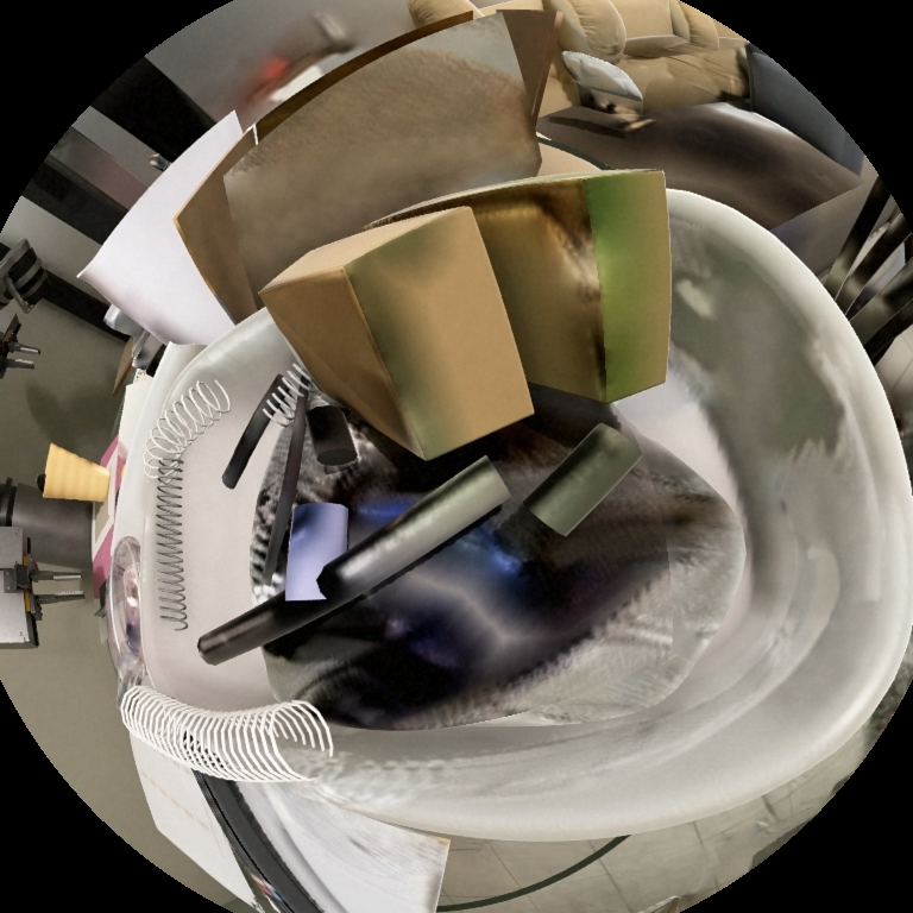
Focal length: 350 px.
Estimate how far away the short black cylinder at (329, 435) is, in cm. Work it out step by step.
Actual size ≈ 2.3 cm
Opposite edges: (320, 406), (339, 464)
Size in pixels = √((339 − 320)² + (464 − 406)²) = 61 px
Depth = focal length × actual size / size in pixels = 350 × 2.3 / 61 = 13.2 cm
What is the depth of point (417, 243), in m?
0.073
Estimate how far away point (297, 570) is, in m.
0.103
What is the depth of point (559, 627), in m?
0.097
